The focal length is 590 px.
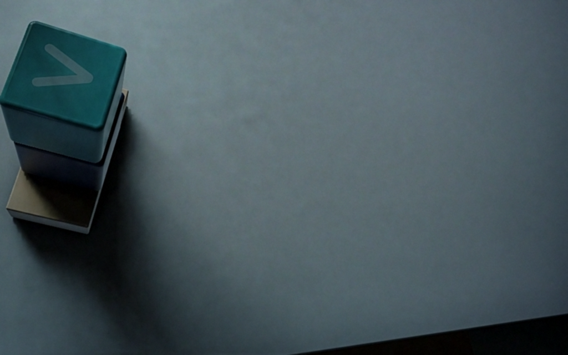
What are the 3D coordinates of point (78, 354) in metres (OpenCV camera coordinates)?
(-0.076, 0.065, 0.218)

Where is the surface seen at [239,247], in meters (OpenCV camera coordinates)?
(-0.019, 0.030, 0.250)

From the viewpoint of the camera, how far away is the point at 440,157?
0.30 metres

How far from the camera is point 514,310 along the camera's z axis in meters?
0.28

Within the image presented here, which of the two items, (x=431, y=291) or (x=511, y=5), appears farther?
(x=511, y=5)

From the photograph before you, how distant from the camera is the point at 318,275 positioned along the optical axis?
257 millimetres

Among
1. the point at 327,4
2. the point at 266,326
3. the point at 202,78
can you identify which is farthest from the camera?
the point at 327,4

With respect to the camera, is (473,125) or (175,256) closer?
(175,256)

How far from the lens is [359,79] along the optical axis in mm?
296

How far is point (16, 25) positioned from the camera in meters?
0.25

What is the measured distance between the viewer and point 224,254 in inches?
9.73

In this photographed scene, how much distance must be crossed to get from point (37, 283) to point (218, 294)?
0.07 m

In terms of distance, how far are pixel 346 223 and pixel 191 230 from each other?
71 millimetres

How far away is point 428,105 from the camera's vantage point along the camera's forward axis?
11.99 inches

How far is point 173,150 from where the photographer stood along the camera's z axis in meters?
0.26

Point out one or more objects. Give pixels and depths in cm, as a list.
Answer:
- teal cube [50, 64]: 17.2 cm
- rectangular block [37, 206]: 21.6 cm

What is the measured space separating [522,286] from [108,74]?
0.716 feet
